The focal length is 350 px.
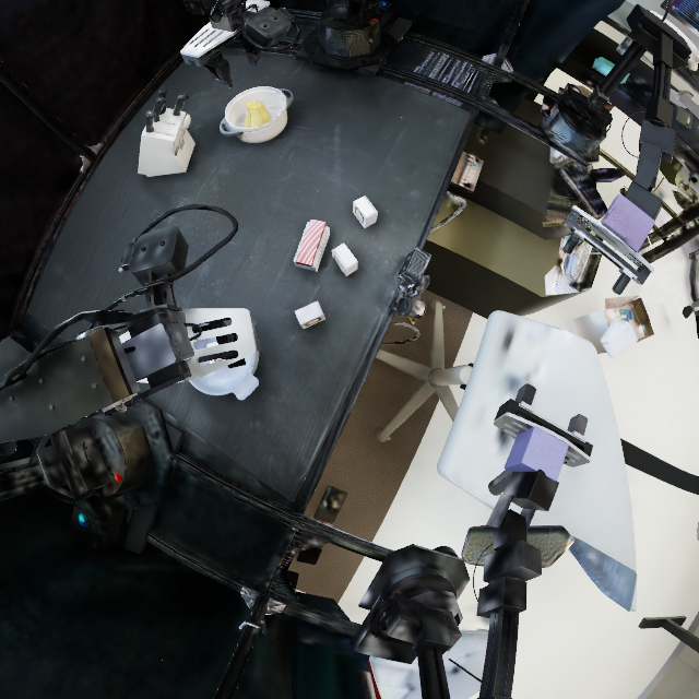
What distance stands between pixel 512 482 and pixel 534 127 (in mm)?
689

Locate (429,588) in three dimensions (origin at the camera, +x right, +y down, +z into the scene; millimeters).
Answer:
(111, 331, 395)

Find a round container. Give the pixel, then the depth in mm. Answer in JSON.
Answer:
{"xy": [269, 97], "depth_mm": 544}

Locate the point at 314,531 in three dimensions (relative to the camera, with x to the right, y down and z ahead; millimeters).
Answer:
(-55, 280, 483)

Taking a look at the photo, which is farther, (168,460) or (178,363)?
(168,460)

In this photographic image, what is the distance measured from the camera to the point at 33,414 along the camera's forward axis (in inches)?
5.59

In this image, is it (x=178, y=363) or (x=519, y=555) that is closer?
(x=178, y=363)

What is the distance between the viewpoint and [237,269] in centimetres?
53.9

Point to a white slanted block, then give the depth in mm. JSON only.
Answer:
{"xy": [154, 164], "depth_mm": 516}

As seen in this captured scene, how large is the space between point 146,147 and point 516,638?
831 millimetres

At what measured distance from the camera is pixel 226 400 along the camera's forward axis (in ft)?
1.696

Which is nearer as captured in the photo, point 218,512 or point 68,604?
point 68,604

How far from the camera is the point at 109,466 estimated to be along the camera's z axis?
403 mm

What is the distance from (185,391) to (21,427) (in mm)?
388

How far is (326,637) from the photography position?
0.498 meters

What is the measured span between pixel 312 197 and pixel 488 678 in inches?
26.72

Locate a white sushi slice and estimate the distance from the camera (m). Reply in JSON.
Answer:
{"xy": [350, 268], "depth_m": 0.506}

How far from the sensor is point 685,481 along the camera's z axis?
81.8 cm

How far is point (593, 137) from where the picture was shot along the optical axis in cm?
46.9

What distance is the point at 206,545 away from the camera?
1.615ft
